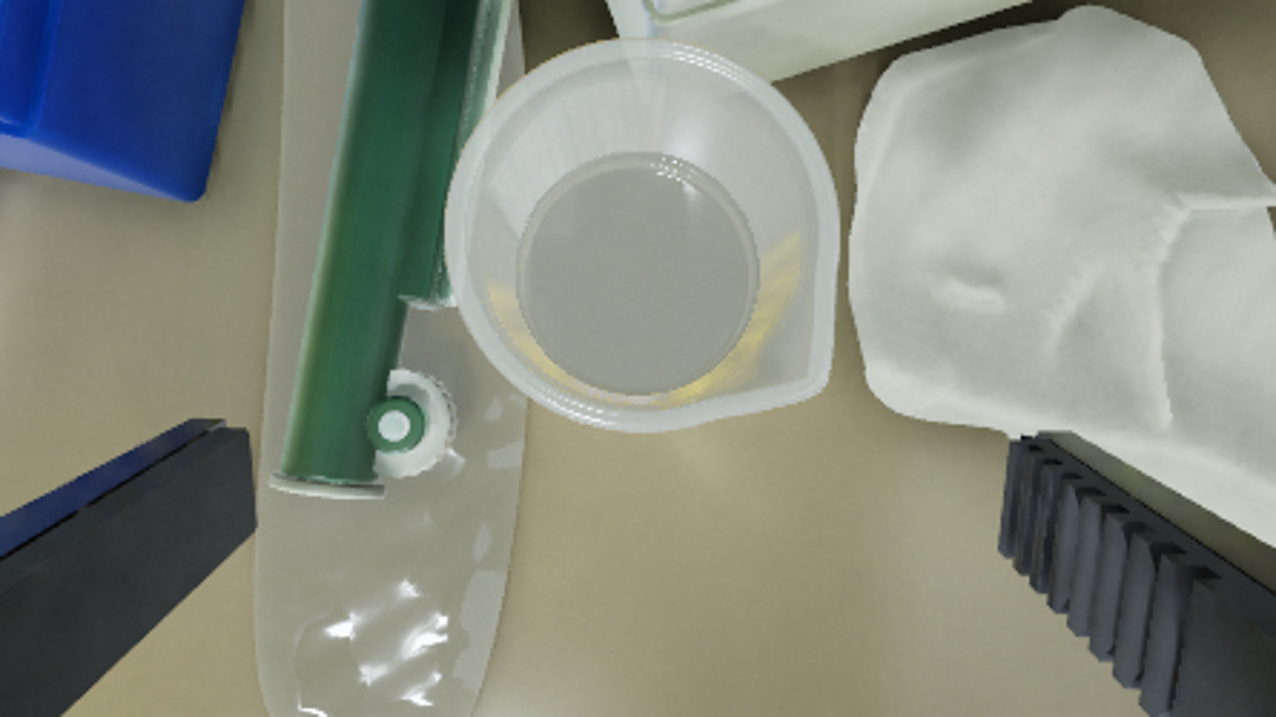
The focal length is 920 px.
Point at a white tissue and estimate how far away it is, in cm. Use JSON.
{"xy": [1108, 207], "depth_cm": 20.0}
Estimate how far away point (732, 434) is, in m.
0.207
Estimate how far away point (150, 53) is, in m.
0.177
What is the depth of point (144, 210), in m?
0.207
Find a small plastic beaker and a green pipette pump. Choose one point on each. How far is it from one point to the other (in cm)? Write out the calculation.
Small plastic beaker: at (623, 196), depth: about 19.6 cm
Green pipette pump: at (460, 32), depth: about 19.1 cm
Gap across the image: about 4.7 cm
Depth gap = 19.6 - 19.1 = 0.5 cm
Total distance = sqrt(gap across the image^2 + depth gap^2) = sqrt(4.7^2 + 0.5^2) = 4.7 cm
